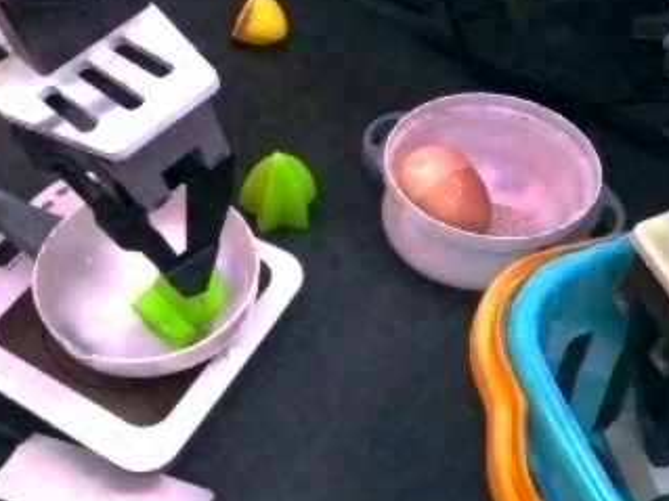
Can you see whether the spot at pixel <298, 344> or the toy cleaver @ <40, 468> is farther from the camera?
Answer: the spot at pixel <298, 344>
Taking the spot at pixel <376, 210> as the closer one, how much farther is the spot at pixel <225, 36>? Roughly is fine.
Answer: approximately 11 cm
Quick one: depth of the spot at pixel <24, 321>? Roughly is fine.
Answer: approximately 37 cm
